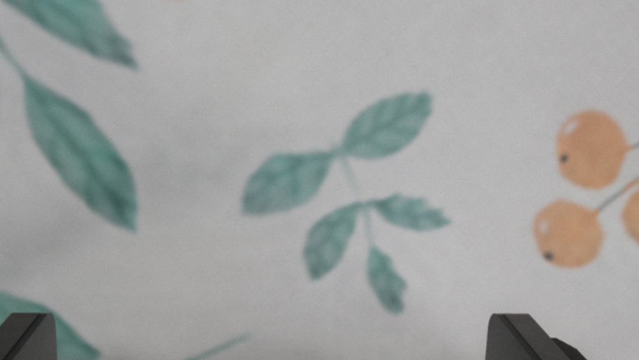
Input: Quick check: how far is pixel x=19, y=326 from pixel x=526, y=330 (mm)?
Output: Somewhere around 92 mm.
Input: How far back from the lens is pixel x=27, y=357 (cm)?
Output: Estimated at 12.4 cm.
